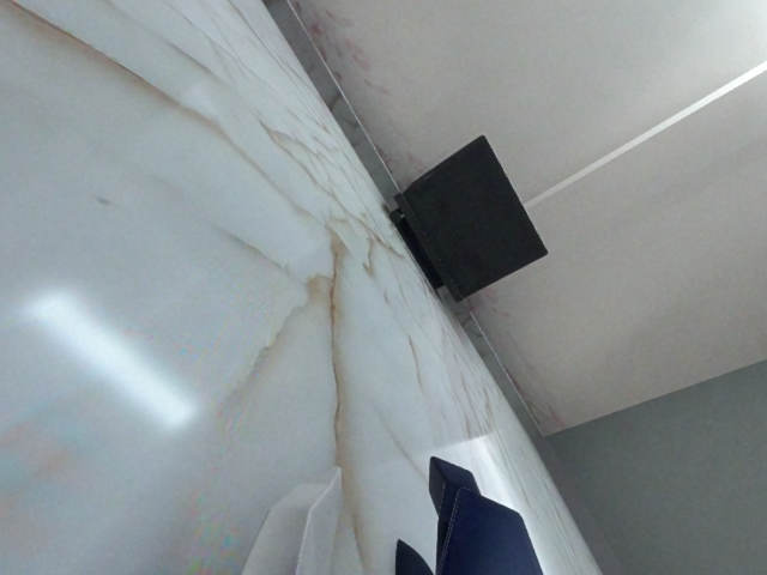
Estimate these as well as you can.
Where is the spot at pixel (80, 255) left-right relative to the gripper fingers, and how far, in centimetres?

Maybe 10.1 centimetres left.

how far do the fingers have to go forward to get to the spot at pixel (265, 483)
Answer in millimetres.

Looks like 11 millimetres.

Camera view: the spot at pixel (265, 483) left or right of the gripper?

The spot at pixel (265, 483)? left.

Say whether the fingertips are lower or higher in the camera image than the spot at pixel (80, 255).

In the camera image, the fingertips appear lower than the spot at pixel (80, 255).

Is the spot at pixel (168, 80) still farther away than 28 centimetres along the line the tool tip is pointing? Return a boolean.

false

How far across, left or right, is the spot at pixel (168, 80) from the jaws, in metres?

0.153 metres left, roughly.

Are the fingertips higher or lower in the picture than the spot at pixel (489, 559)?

In the picture, the fingertips appear higher than the spot at pixel (489, 559).

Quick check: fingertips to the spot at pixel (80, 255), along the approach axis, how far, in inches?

0.5 inches or so.

